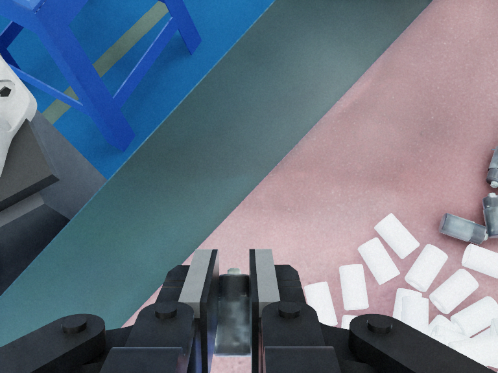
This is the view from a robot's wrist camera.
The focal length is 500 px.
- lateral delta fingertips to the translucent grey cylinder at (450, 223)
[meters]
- 0.122 m right
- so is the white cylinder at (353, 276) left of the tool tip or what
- No
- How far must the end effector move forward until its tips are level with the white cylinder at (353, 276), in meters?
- 0.127 m
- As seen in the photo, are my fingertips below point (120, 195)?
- Yes
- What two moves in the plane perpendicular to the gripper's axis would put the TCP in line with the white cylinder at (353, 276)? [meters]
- 0.063 m right and 0.054 m down
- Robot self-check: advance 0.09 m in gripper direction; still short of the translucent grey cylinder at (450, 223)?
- Yes
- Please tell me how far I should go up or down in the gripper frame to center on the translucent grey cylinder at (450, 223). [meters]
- 0.027 m down
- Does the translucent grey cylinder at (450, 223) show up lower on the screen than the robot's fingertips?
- No
